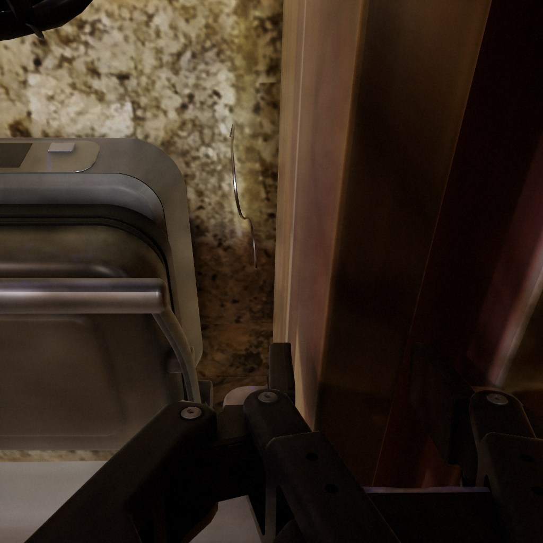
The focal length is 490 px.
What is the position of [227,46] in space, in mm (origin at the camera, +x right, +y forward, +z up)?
(-35, 386, 178)

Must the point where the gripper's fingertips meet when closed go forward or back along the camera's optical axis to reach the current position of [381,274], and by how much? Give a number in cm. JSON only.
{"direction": "back", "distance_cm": 5.2}

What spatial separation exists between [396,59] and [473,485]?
0.334 feet

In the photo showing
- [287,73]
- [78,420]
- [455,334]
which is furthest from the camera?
[78,420]

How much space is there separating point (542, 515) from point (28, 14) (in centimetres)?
12.4

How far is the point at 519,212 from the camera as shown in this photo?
0.417ft

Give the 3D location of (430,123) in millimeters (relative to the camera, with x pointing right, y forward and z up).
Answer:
(31, 95, 29)

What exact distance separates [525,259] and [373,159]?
0.055 m

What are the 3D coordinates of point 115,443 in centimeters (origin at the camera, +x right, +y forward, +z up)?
(-14.0, 43.7, -15.4)

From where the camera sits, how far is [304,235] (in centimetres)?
18.7

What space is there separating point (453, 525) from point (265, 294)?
0.446 metres

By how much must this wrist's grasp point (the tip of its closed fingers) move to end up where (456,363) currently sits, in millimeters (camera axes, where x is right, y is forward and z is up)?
(37, 1, 1)

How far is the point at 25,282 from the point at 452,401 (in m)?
0.241

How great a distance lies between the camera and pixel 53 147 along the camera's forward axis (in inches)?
15.55

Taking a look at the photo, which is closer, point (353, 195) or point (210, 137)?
point (353, 195)

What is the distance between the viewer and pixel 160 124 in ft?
1.383

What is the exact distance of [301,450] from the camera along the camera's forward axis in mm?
91

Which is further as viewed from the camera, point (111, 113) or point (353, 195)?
point (111, 113)

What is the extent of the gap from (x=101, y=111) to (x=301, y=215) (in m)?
0.290

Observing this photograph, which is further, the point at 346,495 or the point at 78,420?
the point at 78,420

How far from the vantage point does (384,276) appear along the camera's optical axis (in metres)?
0.115

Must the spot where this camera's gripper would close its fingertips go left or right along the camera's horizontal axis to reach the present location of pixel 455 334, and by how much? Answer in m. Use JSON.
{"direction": "right", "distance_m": 0.037}

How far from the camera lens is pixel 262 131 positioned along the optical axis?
425mm

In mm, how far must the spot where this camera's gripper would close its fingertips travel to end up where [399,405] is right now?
87

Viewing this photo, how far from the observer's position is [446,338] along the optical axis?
178mm

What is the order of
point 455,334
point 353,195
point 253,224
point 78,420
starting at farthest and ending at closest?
1. point 253,224
2. point 78,420
3. point 455,334
4. point 353,195

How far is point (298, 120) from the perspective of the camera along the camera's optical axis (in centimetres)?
21.6
